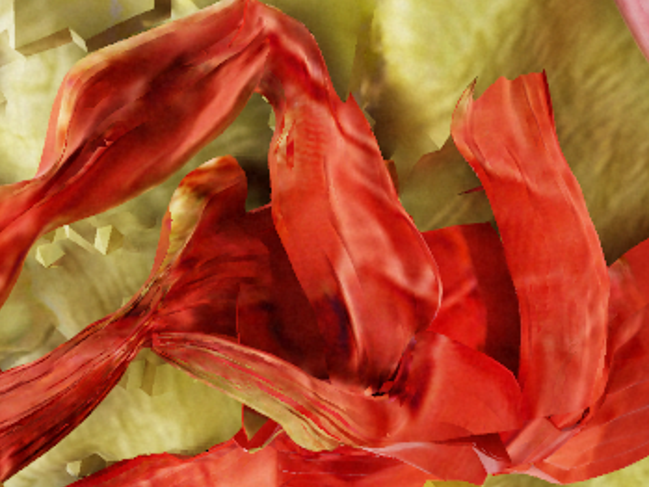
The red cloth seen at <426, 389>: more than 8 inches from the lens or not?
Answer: no
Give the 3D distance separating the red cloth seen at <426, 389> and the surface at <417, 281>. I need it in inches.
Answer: 0.7
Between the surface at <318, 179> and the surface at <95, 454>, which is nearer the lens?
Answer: surface at <318, 179>
